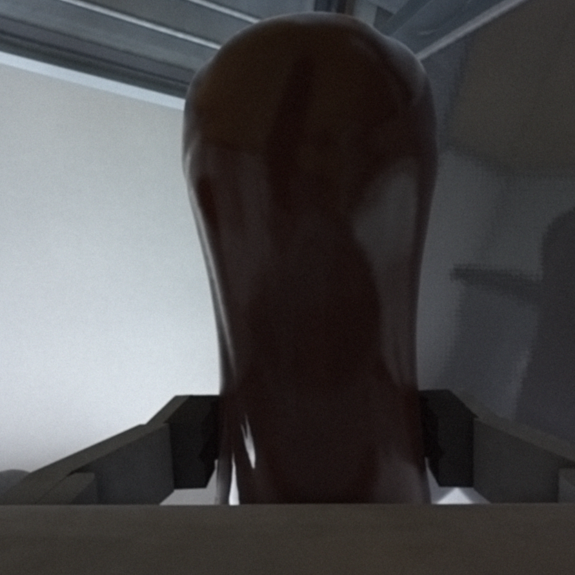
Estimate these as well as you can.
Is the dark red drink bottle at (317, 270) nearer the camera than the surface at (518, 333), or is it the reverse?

dark red drink bottle at (317, 270)

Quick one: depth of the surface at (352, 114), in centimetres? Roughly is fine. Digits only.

4

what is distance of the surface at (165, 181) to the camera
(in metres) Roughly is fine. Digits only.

1.58

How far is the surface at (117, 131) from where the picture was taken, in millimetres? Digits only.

1452

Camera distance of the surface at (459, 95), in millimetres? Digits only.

137

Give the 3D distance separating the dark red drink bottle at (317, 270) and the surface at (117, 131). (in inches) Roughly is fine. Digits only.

74

